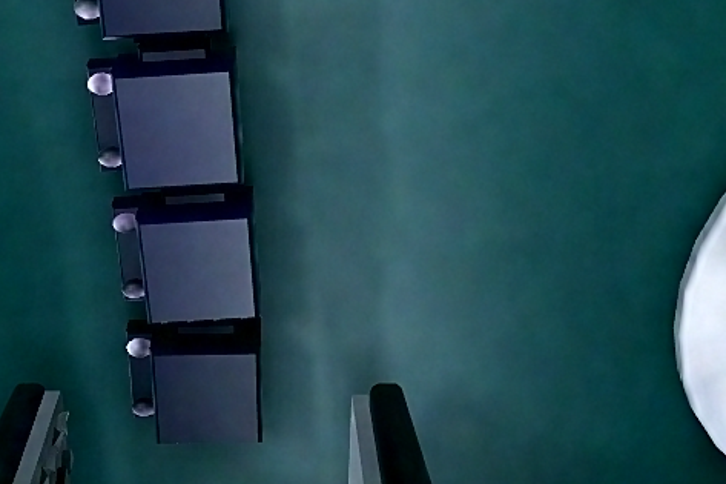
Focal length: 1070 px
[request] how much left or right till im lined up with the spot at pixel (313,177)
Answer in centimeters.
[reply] 1.4 centimeters to the right
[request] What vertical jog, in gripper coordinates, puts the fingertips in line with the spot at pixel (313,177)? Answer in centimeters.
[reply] 3.5 centimeters up
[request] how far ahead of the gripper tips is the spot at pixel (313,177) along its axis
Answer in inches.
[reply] about 0.7 inches
